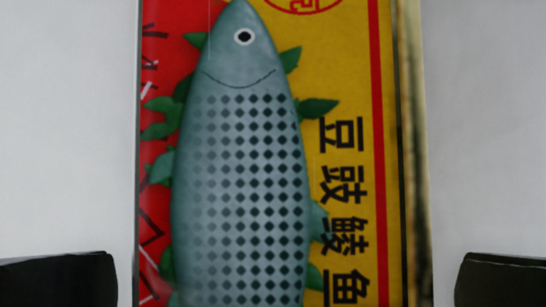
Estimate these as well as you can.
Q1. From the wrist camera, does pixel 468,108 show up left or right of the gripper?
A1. Right.

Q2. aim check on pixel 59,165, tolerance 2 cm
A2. no

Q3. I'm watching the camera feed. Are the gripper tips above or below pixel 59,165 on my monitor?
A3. The gripper tips appear below pixel 59,165 in the photo.

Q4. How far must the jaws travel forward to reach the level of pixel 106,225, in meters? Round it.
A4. Still 0.03 m.

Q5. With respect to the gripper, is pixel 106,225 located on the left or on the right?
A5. Easy: left.

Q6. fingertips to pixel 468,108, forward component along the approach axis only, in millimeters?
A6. Approx. 52 mm.

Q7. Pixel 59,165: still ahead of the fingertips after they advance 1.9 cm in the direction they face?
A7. yes

